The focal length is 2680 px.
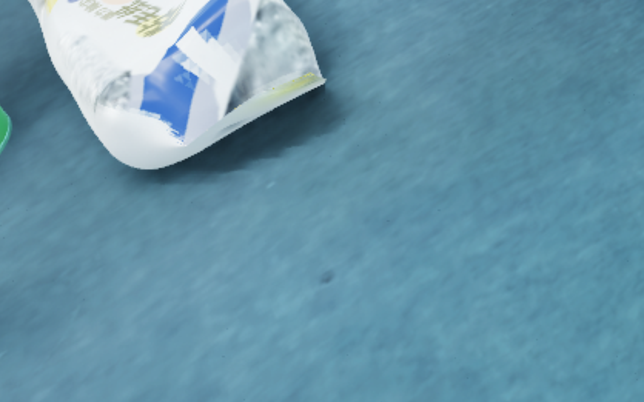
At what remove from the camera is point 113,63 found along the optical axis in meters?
1.177

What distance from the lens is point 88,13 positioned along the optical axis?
1.233 m

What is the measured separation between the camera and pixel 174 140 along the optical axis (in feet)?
3.773

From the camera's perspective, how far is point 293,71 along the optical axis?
1164mm

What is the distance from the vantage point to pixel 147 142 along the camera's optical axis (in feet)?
3.797

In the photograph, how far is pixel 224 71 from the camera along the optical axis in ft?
3.794

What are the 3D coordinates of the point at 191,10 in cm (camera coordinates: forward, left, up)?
(117.3, 5.7, 8.4)

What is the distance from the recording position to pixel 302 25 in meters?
1.177

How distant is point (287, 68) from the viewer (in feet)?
3.816

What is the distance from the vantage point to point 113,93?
1.155m

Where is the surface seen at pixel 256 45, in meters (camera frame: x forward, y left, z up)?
(1.159, 0.028, 0.067)
